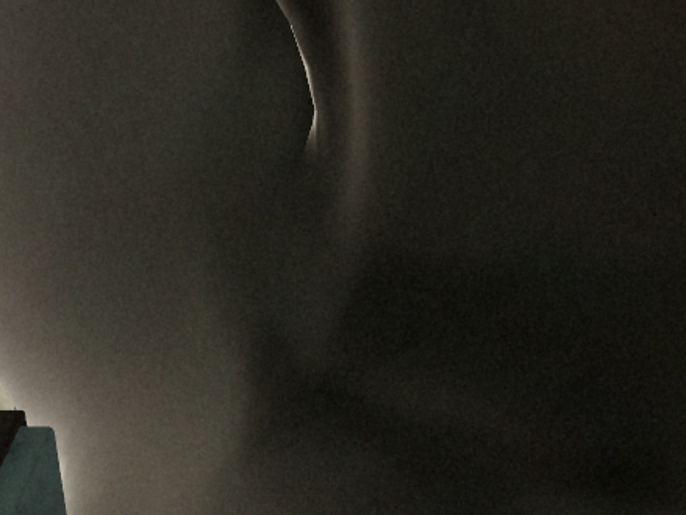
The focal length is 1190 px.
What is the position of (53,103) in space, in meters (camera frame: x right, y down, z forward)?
(-0.043, -0.023, 0.180)

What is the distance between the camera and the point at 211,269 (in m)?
0.15

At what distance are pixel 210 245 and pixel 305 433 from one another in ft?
0.10

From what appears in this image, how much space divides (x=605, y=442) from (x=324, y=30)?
5.5 centimetres

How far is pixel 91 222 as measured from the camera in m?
0.18

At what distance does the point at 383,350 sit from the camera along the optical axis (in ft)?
0.40

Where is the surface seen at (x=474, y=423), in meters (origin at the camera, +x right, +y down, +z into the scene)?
(0.014, 0.018, 0.125)

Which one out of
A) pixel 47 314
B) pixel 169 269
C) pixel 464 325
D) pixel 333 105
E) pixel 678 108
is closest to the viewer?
pixel 678 108

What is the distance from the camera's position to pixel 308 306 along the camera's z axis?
5.16 inches

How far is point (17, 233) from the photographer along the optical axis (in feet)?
0.66

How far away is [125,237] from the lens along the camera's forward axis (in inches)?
6.66

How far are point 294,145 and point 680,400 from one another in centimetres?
5.8

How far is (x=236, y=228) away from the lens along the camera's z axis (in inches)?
5.83

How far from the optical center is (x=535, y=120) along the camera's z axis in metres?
0.10

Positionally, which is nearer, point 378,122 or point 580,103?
point 580,103

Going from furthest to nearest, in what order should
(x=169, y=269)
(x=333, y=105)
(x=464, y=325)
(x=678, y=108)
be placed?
(x=169, y=269), (x=333, y=105), (x=464, y=325), (x=678, y=108)

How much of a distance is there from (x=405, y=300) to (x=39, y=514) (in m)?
0.04

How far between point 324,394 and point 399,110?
3.2 centimetres

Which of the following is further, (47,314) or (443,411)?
(47,314)

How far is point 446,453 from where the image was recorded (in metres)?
0.13

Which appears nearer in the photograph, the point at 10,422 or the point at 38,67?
the point at 10,422

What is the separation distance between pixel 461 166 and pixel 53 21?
0.08 meters

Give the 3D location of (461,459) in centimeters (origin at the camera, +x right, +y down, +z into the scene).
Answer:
(1.3, 2.2, 13.0)
